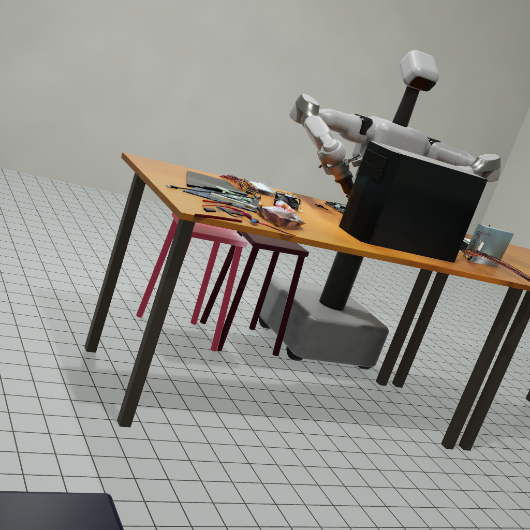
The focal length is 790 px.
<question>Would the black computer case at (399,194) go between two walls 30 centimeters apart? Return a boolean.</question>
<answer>false</answer>
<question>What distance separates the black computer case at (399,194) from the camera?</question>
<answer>approximately 280 centimeters</answer>
